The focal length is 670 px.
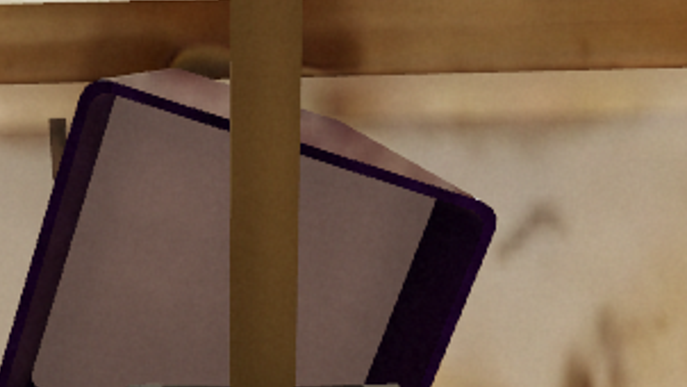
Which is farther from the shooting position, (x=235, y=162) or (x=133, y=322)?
(x=133, y=322)

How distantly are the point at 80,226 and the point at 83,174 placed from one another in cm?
1.6

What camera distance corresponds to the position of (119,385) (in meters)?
0.140

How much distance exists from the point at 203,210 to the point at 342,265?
31 millimetres

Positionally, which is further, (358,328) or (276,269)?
(358,328)

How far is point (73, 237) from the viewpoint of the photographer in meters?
0.130

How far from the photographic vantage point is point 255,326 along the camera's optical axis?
91 millimetres

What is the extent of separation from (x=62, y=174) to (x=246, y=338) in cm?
4.3

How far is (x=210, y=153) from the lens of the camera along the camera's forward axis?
131mm

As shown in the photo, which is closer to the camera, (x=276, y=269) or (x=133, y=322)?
(x=276, y=269)

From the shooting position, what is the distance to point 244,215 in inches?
3.43

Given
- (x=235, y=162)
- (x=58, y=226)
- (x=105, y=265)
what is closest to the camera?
(x=235, y=162)

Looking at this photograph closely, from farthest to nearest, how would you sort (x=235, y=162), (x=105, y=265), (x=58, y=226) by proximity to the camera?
(x=105, y=265) > (x=58, y=226) > (x=235, y=162)

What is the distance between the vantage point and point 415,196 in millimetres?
140

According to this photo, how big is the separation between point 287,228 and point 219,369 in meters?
0.066

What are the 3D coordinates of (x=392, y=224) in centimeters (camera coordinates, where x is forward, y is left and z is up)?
(14.1, -0.9, -0.6)

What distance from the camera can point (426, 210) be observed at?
141 millimetres

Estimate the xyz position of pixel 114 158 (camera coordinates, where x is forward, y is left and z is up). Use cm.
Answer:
(12.8, 4.6, 0.7)

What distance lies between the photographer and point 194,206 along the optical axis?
13.3 cm

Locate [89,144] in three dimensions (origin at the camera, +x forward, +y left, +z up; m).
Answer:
(0.115, 0.046, 0.009)

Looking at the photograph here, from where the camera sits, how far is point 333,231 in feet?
0.457
